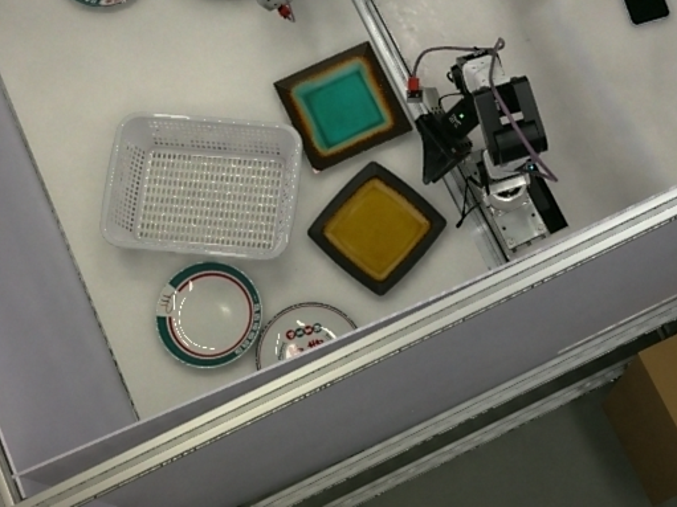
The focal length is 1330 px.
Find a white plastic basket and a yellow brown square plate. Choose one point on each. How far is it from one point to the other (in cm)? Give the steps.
White plastic basket: at (126, 240), depth ≈ 250.1 cm
Yellow brown square plate: at (374, 215), depth ≈ 252.7 cm
Difference in the image plane ≈ 46.8 cm
Depth difference = 252.7 - 250.1 = 2.6 cm
Distance = sqrt(difference in the image plane^2 + depth difference^2) = sqrt(46.8^2 + 2.6^2) = 46.9 cm
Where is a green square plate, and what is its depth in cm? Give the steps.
Location: (343, 121)
Edges: (321, 60), (364, 152)
Size in pixels = sqrt((364 - 321)^2 + (152 - 60)^2) = 102 px
Actual size ≈ 20.7 cm
Distance from the camera = focal length * actual size / size in pixels = 1330 * 20.7 / 102 = 269.9 cm
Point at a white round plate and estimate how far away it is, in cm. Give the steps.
Location: (211, 307)
Edges: (208, 260), (208, 368)
Size in pixels = 368 - 260 = 108 px
Actual size ≈ 20.2 cm
Distance from the camera = focal length * actual size / size in pixels = 1330 * 20.2 / 108 = 248.8 cm
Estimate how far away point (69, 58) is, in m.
2.677
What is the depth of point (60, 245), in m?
2.506
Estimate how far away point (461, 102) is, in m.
2.395
